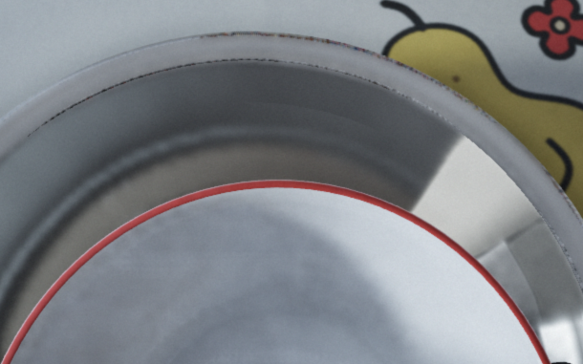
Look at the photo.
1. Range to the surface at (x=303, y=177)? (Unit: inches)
6.4in.
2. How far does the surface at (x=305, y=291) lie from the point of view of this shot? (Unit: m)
0.131m.
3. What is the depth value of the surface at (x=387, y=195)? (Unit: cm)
15.8cm.
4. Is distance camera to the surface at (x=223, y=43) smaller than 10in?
Yes.
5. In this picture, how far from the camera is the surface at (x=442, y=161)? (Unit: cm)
14.9cm.
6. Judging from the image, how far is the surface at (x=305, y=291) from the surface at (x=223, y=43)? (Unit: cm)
5.7cm.
